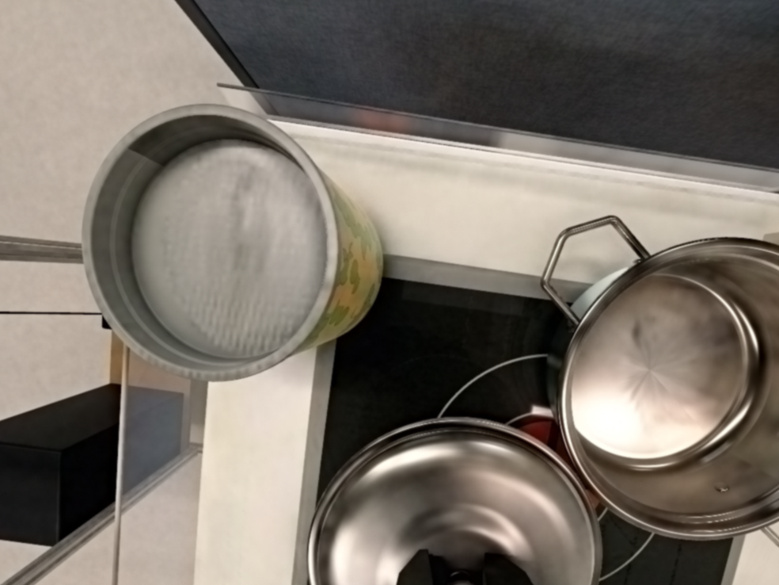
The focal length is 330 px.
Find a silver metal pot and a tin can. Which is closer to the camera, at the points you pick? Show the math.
Silver metal pot: at (640, 411), depth ≈ 13.8 cm
Tin can: at (216, 190), depth ≈ 9.0 cm
Comparison: 9.0 < 13.8
Closer: tin can
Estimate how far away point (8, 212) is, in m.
0.806
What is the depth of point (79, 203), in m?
0.802
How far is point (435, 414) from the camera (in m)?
0.140
